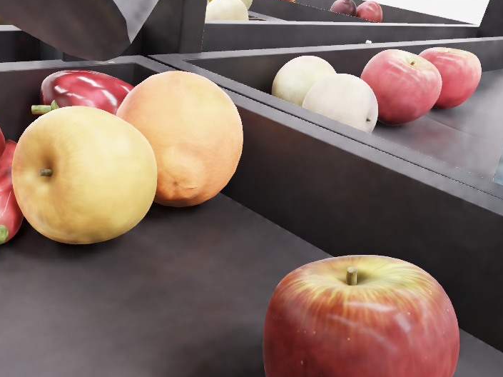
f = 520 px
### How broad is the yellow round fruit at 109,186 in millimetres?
Maybe 83 mm.

